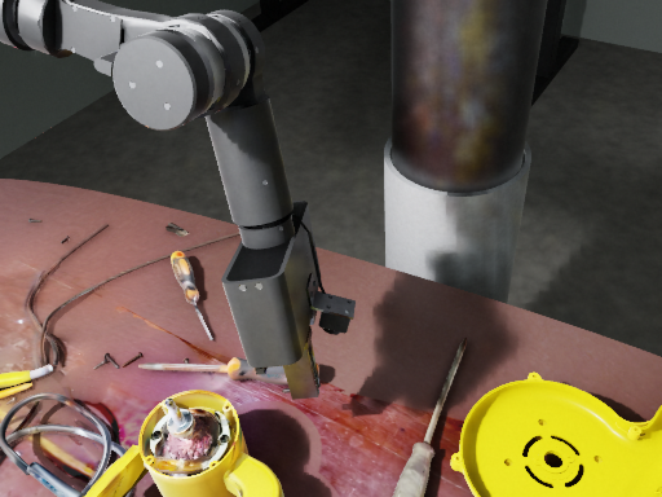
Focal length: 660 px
How far off is point x=445, y=350 from whoever took this picture?
[1] 107.5cm [2] 165.9cm [3] 69.7cm [4] 45.2cm
Answer: [3] 69.7cm
What's the depth to the dark grey cord at x=3, y=425?
[1] 13.2cm [2] 131.6cm [3] 28.4cm [4] 61.2cm
Answer: [4] 61.2cm
What's the distance from my viewpoint to the grey handled screwdriver at x=419, y=471?
[1] 57.4cm [2] 32.2cm [3] 10.1cm [4] 18.0cm
Answer: [1] 57.4cm
Could you estimate how far point x=42, y=496 is from the camera?
[1] 37.3cm [2] 60.4cm
Answer: [2] 60.4cm
Determine whether point x=167, y=311 or point x=383, y=205 is closer to the camera.
[1] point x=383, y=205 [2] point x=167, y=311
Answer: [2] point x=167, y=311
How much further away from here is point x=140, y=242 than point x=69, y=365?
[1] 14.2cm [2] 7.2cm
Answer: [1] 14.2cm
How far is point x=331, y=159 from me, looking through this camera?
[1] 224.3cm [2] 485.5cm [3] 1051.0cm [4] 2275.0cm
Answer: [1] 224.3cm
